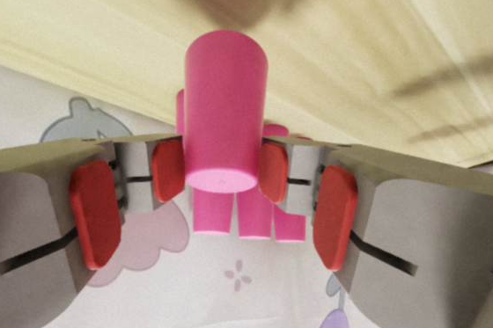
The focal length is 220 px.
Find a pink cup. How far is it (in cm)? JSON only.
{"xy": [232, 57], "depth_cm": 12.7}
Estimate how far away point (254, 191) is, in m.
0.288
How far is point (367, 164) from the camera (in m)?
0.057
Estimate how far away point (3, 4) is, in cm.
18.7
